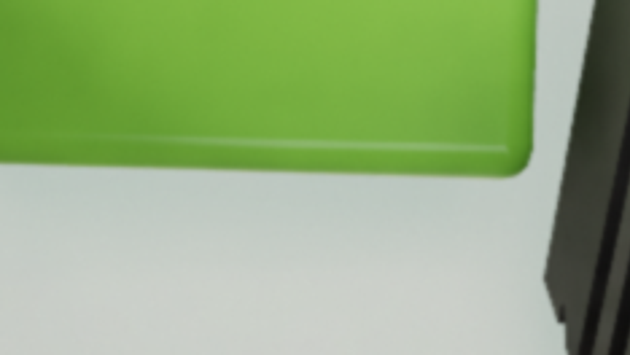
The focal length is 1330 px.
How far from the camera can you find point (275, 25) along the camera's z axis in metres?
0.062

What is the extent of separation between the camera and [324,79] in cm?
6.3

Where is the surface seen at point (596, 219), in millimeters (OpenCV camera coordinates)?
(14, 2, 66)

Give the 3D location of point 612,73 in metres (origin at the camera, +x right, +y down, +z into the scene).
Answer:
(0.014, -0.005, 0.064)

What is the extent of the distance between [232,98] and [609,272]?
20mm

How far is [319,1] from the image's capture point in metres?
0.062

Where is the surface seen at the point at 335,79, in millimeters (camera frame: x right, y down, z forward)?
(1, -5, 63)

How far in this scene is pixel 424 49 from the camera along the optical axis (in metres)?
0.063

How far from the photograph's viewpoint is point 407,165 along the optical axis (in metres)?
0.063

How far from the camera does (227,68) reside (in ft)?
0.204

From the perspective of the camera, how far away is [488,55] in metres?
0.063

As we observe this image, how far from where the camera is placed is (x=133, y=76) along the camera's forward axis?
0.203ft

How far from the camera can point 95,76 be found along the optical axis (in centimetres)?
6.2
